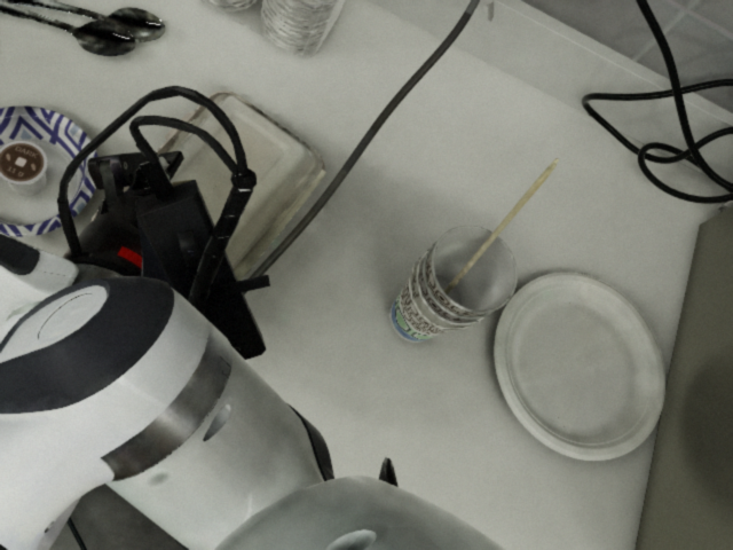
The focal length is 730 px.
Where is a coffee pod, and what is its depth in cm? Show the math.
Location: (30, 162)
Edge pixels: (24, 141), (24, 195)
Apparent size = 195 - 141 = 54 px
Actual size ≈ 5.8 cm
Depth = focal length · actual size / apparent size = 730 · 5.8 / 54 = 78.4 cm
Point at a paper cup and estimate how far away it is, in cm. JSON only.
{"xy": [412, 329], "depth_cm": 79.3}
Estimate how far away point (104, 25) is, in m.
0.863
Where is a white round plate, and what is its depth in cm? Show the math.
Location: (566, 353)
Edge pixels: (536, 279), (623, 454)
Apparent size = √((623 - 536)² + (454 - 279)²) = 195 px
Actual size ≈ 22.6 cm
Depth = focal length · actual size / apparent size = 730 · 22.6 / 195 = 84.6 cm
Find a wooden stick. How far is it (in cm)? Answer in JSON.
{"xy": [491, 240], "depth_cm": 69.8}
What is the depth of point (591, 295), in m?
0.913
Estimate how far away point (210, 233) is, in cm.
44.9
